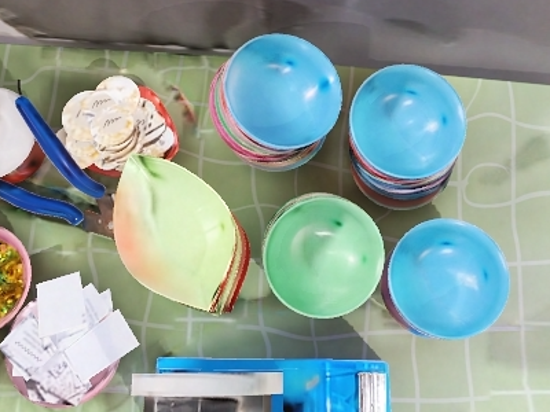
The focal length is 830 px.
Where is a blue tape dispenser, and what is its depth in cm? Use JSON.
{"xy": [351, 404], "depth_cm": 52.4}
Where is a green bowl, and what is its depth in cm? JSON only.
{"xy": [329, 280], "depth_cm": 55.7}
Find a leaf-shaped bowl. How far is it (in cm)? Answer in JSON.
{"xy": [167, 257], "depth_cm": 53.8}
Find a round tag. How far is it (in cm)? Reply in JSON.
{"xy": [153, 131], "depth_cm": 62.2}
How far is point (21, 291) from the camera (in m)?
0.599
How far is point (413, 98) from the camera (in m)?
0.564
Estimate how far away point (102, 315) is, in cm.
57.5
